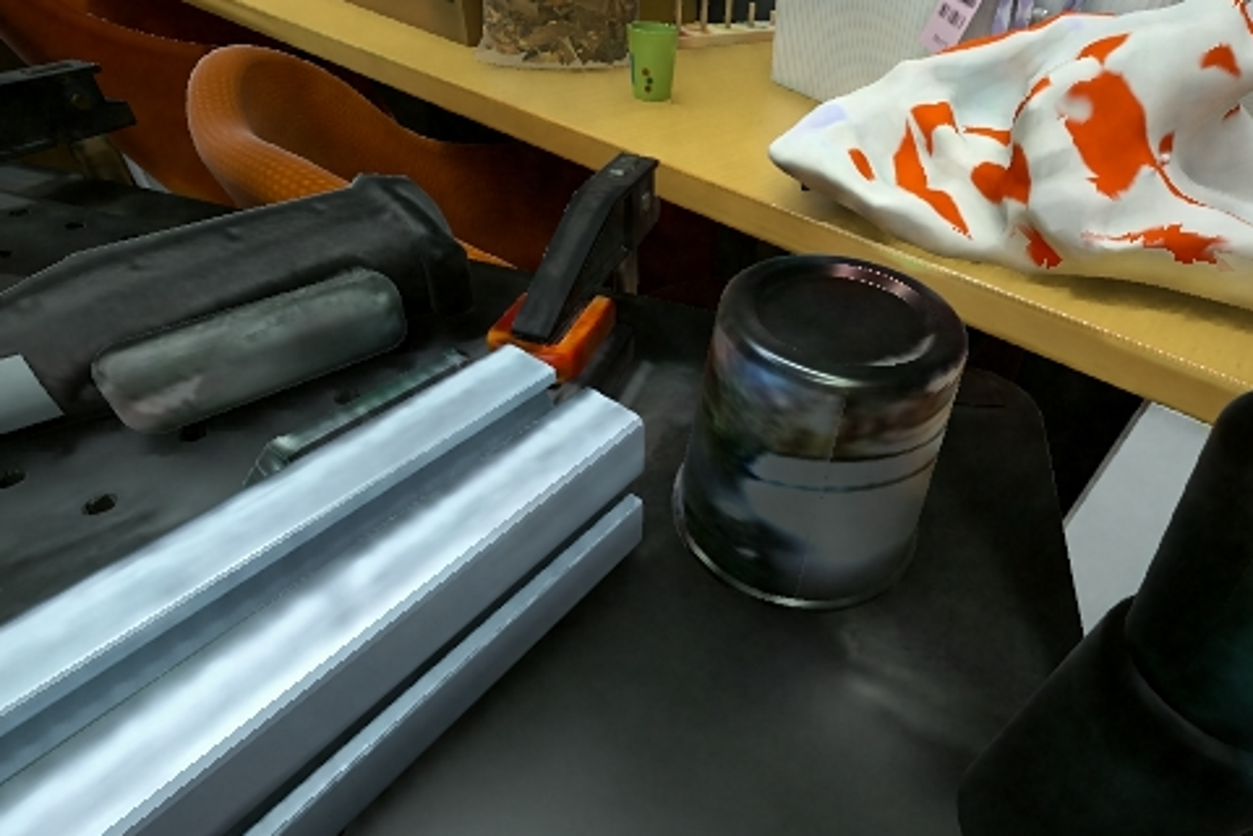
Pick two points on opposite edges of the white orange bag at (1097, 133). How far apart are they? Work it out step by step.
True size ≈ 13.9 cm
Endpoints: (1073, 274), (1119, 15)
Size in the image = √((1119 - 1073)² + (274 - 15)²) = 263 px
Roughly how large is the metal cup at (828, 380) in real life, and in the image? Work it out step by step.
True size ≈ 8.5 cm
Endpoints: (769, 605), (861, 259)
Size in the image = √((861 - 769)² + (605 - 259)²) = 358 px
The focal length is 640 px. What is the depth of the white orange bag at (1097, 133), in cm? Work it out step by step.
Distance = focal length · true size / size in the image = 640 · 13.9 / 263 = 33.8 cm
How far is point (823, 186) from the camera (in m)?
0.395
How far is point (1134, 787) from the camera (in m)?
0.083
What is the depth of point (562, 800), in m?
0.120
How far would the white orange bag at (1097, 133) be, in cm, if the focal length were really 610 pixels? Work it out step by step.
Distance = focal length · true size / size in the image = 610 · 13.9 / 263 = 32.2 cm
